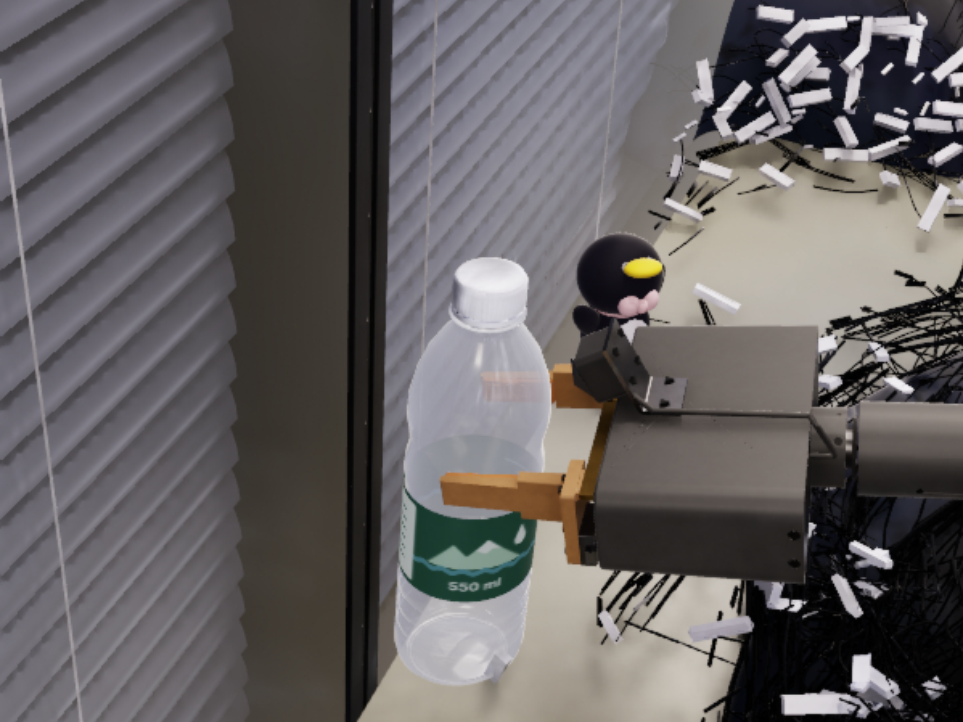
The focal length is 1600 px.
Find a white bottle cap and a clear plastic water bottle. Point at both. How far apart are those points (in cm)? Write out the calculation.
White bottle cap: pixel (486, 291), depth ≈ 67.6 cm
Clear plastic water bottle: pixel (491, 406), depth ≈ 69.5 cm
Offset across the image ≈ 4.8 cm
Depth offset = 69.5 - 67.6 = 1.9 cm
Total distance = √(offset across the image² + depth offset²) = √(4.8² + 1.9²) = 5.2 cm
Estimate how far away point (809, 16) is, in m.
1.347
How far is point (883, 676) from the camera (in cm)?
72.0
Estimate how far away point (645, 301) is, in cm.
99.2
